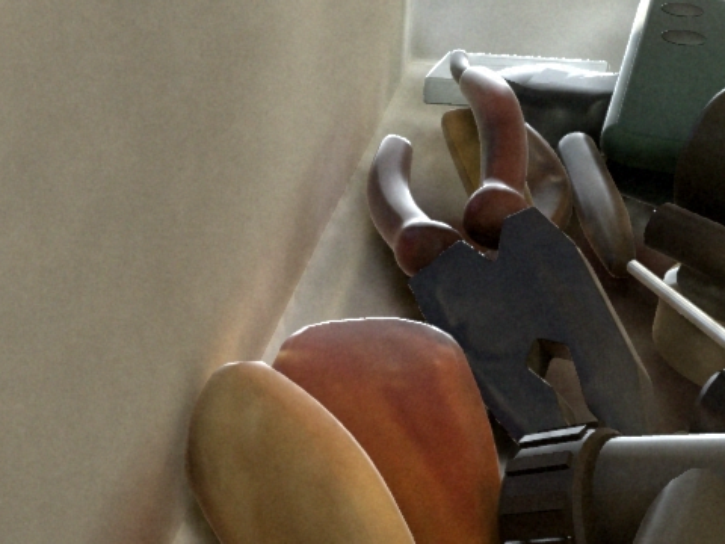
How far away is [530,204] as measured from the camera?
28.9 centimetres

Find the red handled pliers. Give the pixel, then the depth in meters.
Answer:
(511,361), 0.222 meters

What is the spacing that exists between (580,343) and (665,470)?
0.200 feet

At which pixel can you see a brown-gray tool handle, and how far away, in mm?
(585, 180), 316 mm

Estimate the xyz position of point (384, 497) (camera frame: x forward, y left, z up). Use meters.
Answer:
(0.158, -0.004, -0.040)

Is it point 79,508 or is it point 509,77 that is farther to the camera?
point 509,77

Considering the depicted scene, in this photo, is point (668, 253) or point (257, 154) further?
point (668, 253)

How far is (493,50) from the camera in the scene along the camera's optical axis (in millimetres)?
477

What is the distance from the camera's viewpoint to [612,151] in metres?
0.318

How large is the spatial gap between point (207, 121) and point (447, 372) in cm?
8.1

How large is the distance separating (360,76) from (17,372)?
25.0cm

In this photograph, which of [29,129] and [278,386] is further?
[278,386]

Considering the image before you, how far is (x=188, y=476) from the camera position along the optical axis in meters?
0.189

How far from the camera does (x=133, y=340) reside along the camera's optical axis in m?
0.155

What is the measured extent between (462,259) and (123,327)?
4.91 inches

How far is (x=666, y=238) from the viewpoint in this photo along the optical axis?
0.255 meters

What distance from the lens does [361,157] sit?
0.368 m

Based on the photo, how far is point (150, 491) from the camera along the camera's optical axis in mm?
173

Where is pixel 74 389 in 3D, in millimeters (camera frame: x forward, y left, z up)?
(134, 42, -17)
